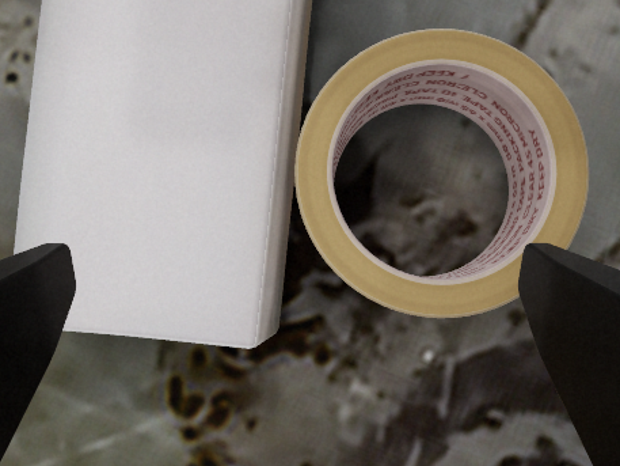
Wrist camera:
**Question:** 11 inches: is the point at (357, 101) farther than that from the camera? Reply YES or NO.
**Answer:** NO

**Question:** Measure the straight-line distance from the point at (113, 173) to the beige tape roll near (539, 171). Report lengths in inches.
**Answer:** 5.8 inches

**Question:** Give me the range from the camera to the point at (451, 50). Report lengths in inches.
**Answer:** 8.1 inches

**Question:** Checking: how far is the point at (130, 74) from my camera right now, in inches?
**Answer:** 8.3 inches

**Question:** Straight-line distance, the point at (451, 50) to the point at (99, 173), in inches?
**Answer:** 5.0 inches

